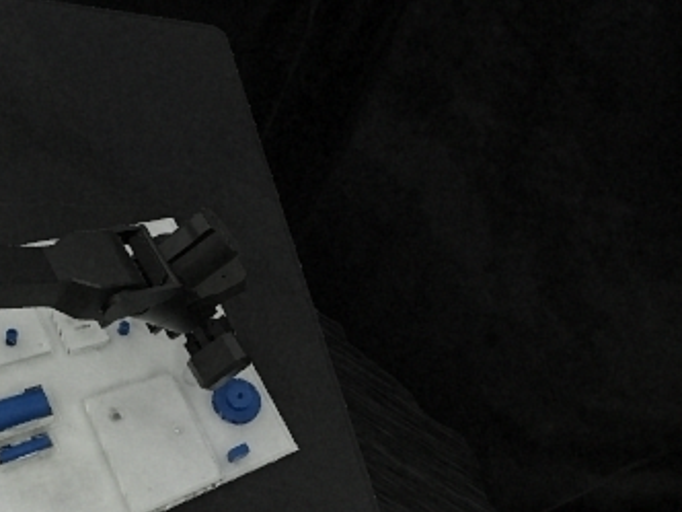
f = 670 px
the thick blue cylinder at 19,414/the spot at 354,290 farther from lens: spot at 354,290
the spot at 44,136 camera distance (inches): 39
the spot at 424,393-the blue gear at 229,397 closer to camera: blue gear at 229,397
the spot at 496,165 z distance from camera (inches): 56
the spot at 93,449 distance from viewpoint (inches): 29
